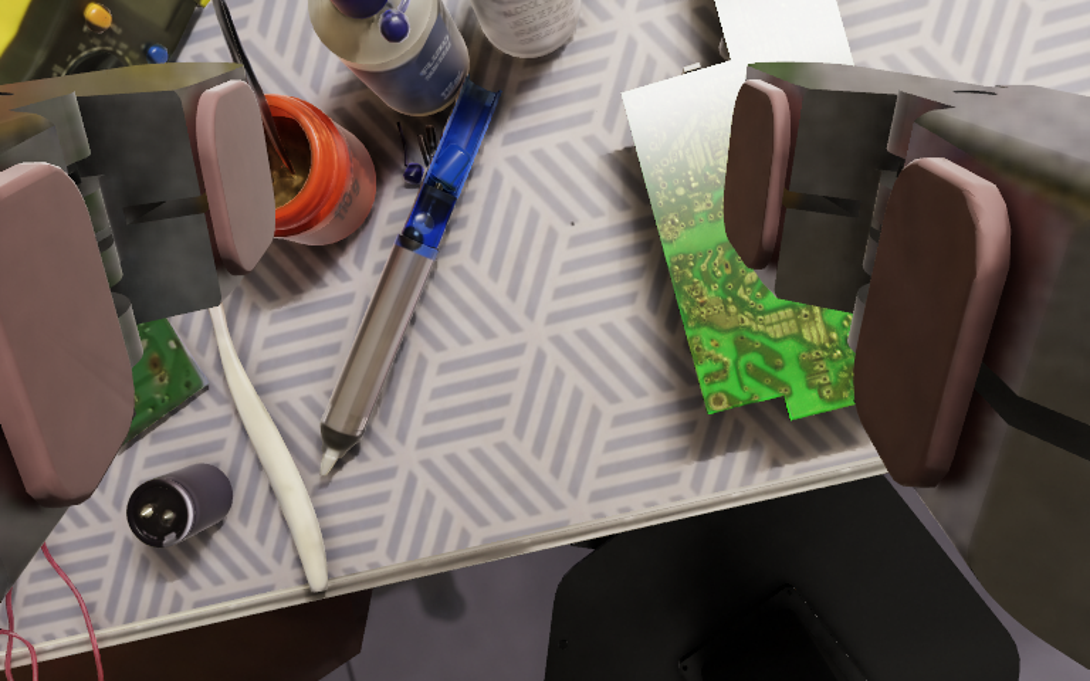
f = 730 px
**Question:** How wide does the large black capacitor seen at column 185, row 515 measure in inches?
**Answer:** 1.3 inches

